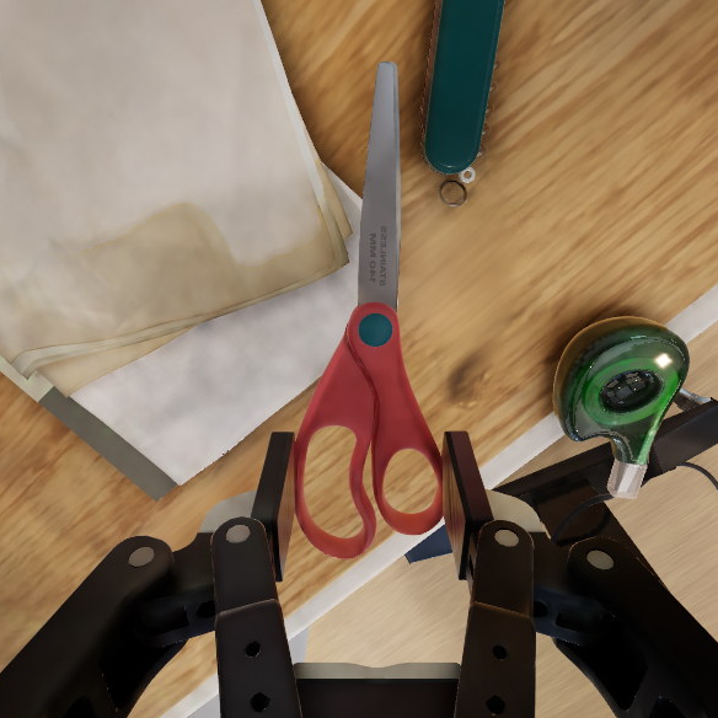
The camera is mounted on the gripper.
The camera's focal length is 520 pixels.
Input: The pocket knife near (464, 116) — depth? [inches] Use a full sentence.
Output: Seen from the camera, the pocket knife near (464, 116) lies at a depth of 7.0 in.
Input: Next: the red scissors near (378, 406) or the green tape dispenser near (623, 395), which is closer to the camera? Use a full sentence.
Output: Comparing how far the red scissors near (378, 406) and the green tape dispenser near (623, 395) are from the camera, the nearer is the red scissors.
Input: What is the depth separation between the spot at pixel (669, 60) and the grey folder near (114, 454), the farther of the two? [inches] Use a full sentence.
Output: The distance from the camera to the grey folder near (114, 454) exceeds that to the spot at pixel (669, 60) by 1.9 in.
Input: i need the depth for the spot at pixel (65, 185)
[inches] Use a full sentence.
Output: Looking through the camera, the spot at pixel (65, 185) is about 7.6 in away.
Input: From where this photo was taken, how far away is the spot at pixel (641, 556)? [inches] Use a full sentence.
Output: The camera is separated from the spot at pixel (641, 556) by 28.0 in.
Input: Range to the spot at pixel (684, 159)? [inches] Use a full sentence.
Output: The camera sees the spot at pixel (684, 159) at a depth of 7.7 in.
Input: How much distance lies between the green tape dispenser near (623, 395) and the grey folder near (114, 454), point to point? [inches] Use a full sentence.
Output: Measured in 3D, the distance from the green tape dispenser near (623, 395) to the grey folder near (114, 454) is 8.7 in.
